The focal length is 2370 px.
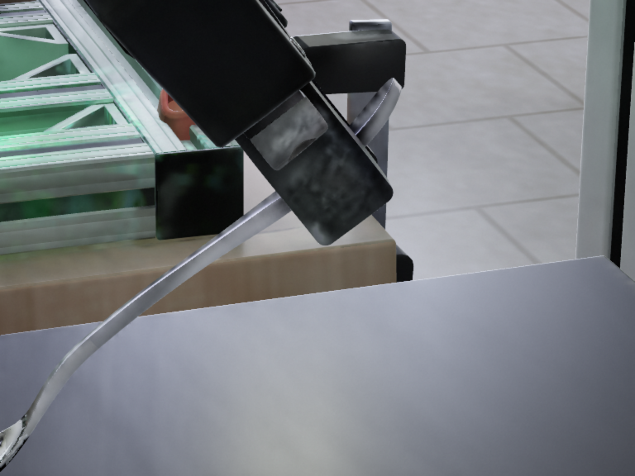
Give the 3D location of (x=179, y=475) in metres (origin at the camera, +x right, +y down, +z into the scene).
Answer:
(-0.048, 0.082, 0.819)

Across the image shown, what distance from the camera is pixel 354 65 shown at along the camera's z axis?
1.08 meters

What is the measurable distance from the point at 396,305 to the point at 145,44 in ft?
1.61

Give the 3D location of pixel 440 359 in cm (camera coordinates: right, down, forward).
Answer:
(4.7, 4.6, 90.8)

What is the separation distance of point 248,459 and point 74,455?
0.200 feet

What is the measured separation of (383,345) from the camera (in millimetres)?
918

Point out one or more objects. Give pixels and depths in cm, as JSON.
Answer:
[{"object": "spoon", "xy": [187, 269], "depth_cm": 55.5}]

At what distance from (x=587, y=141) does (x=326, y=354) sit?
1.432 feet

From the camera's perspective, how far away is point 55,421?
0.86 m

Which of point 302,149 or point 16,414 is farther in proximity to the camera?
point 16,414

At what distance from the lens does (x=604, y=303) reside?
0.96 meters

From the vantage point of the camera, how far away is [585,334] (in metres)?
0.93

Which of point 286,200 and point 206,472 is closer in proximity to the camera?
point 286,200

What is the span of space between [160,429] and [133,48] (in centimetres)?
39.5

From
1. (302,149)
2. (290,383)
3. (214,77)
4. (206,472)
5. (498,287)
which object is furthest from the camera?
(498,287)

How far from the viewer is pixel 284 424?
2.808 feet

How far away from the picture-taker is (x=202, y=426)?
2.802 feet

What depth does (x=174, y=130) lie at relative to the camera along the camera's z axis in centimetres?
106.4
